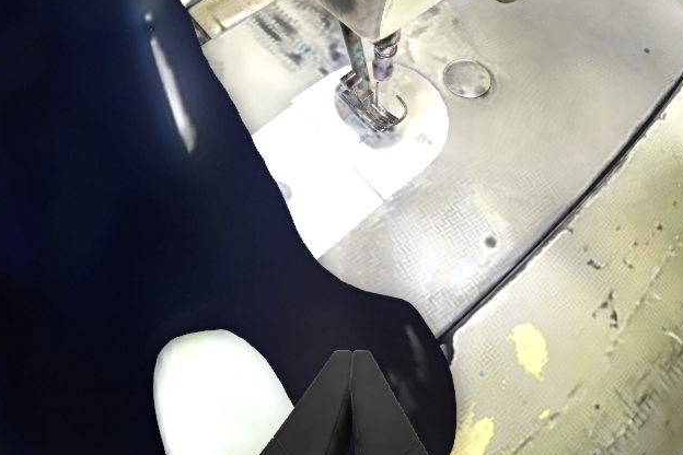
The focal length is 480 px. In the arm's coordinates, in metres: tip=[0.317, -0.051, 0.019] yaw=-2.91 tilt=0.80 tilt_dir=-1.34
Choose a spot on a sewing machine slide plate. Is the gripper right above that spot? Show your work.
Sewing machine slide plate: at (330, 193)
Going straight down, the gripper lands at: (357, 368)
Offset right in the picture ≈ -0.013 m
Offset up in the picture ≈ 0.071 m
Picture right, in the arm's axes = (cos(yaw), sin(yaw)) = (cos(-2.91), sin(-2.91)) = (-0.973, -0.230)
Picture up, in the arm's axes = (-sin(yaw), cos(yaw)) = (0.230, -0.973)
Move = offset right × picture right + offset up × picture up = -0.013 × (-0.973, -0.230) + 0.071 × (0.230, -0.973) = (0.029, -0.066) m
Target = tip + move = (0.317, -0.051) + (0.029, -0.066) = (0.346, -0.117) m
Length of the move = √(0.029² + (-0.066)²) = 0.072 m
Lined up (within 0.02 m)? 0.072 ≥ 0.02, so no
